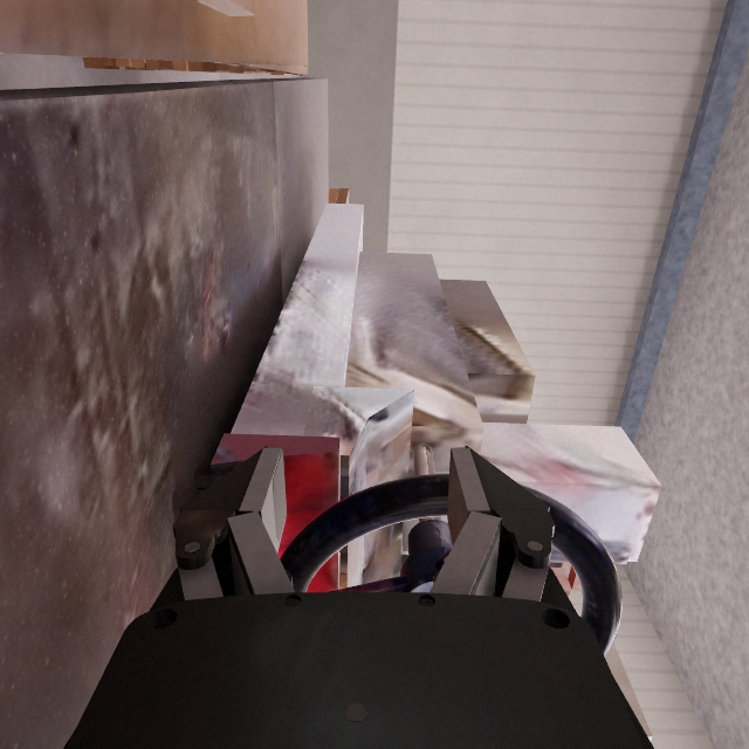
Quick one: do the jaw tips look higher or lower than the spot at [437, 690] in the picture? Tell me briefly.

The jaw tips are higher in the picture.

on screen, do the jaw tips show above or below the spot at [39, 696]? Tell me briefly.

The jaw tips appear above the spot at [39, 696] in the image.

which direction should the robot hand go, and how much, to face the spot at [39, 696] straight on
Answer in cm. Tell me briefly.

That's 14.2 centimetres to the left and 11.6 centimetres down.

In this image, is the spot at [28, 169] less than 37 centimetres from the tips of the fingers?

Yep

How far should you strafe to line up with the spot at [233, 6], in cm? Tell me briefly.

Estimate: 9.6 centimetres to the left.

